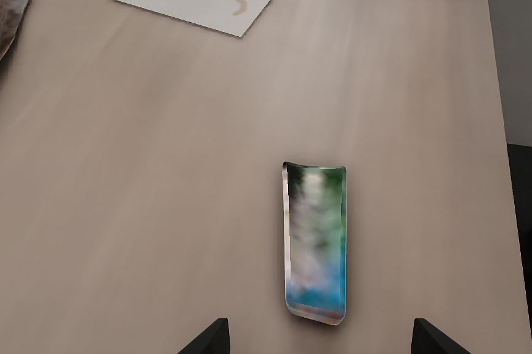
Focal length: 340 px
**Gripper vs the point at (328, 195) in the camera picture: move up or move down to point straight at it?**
Go up.

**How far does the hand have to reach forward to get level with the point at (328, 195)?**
Still 0.086 m.

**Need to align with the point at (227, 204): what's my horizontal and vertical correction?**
Shift 0.054 m to the left and 0.000 m up.

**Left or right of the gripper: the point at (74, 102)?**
Left, no doubt.

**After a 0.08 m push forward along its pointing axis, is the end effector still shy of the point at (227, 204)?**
yes

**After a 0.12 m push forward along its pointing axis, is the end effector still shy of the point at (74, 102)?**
yes

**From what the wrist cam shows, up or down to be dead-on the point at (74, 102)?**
Nudge it up.

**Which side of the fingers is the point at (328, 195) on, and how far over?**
Estimate: 0.007 m to the right.

